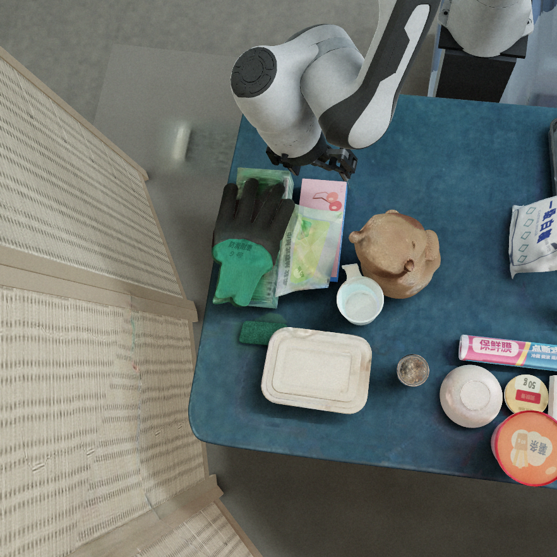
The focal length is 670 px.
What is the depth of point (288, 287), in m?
1.174
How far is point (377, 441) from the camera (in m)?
1.174
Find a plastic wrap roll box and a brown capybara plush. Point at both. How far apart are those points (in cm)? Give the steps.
Plastic wrap roll box: pixel (555, 361), depth ≈ 114.1 cm
Brown capybara plush: pixel (403, 273), depth ≈ 107.3 cm
Gap across the image ≈ 30.6 cm
Depth gap = 114.1 - 107.3 = 6.8 cm
Straight-line distance = sqrt(gap across the image^2 + depth gap^2) = sqrt(30.6^2 + 6.8^2) = 31.3 cm
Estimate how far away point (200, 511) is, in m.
1.664
